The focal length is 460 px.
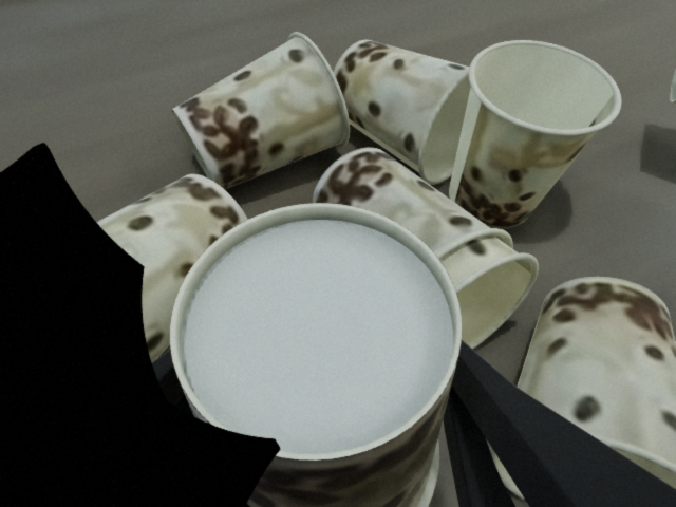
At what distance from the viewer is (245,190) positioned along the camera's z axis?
1.013 feet

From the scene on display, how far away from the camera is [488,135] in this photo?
9.56 inches

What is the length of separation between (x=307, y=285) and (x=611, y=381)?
0.139 m

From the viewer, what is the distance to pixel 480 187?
27.3cm

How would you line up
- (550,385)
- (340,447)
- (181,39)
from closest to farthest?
1. (340,447)
2. (550,385)
3. (181,39)

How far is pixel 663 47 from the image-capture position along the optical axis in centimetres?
42.9

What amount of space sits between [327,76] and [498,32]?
24.6 centimetres

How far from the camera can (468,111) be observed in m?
0.255

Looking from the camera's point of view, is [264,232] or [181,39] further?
[181,39]

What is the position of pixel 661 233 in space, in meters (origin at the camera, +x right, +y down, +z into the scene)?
(0.213, -0.013, 0.303)

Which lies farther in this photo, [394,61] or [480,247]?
[394,61]

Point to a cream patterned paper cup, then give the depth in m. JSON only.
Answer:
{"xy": [304, 98], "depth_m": 0.271}

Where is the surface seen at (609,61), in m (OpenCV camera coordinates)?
(0.244, -0.172, 0.412)

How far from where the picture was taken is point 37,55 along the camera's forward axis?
0.383m

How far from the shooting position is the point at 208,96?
269mm

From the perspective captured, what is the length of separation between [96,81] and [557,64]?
0.336 m

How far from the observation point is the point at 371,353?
8.9cm

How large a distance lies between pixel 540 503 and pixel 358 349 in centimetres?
3.9
